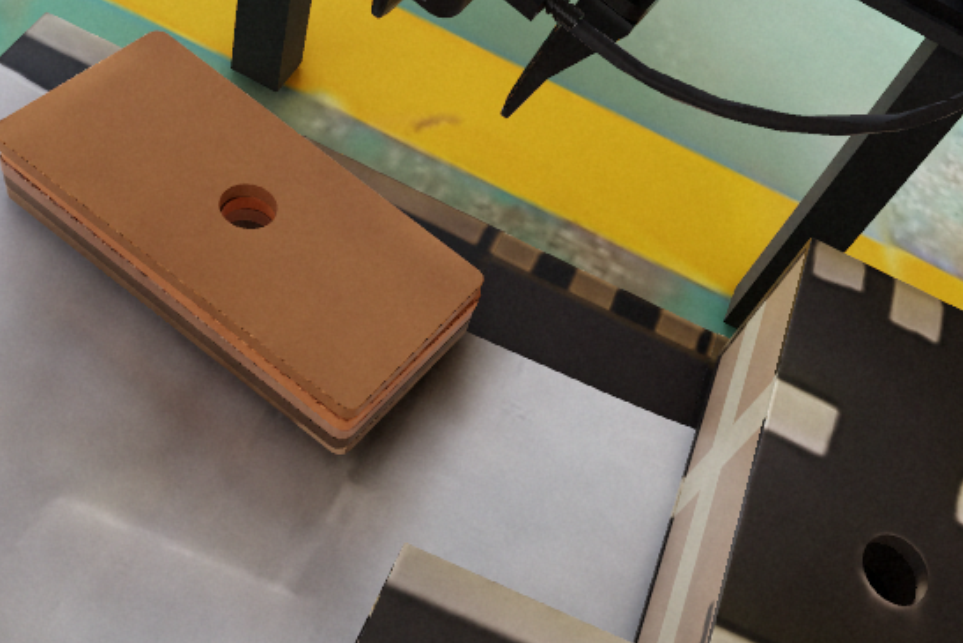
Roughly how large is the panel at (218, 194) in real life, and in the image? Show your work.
Physical size ≈ 20.6 cm
Endpoints: (70, 79), (420, 352)
Apparent size = √((420 - 70)² + (352 - 79)²) = 444 px
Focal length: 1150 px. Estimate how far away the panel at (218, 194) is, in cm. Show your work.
Depth = focal length × physical size / apparent size = 1150 × 20.6 / 444 = 53.4 cm
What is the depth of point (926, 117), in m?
0.361
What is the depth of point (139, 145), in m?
0.520
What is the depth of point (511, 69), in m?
1.056
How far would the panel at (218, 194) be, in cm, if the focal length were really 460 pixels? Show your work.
Depth = focal length × physical size / apparent size = 460 × 20.6 / 444 = 21.3 cm
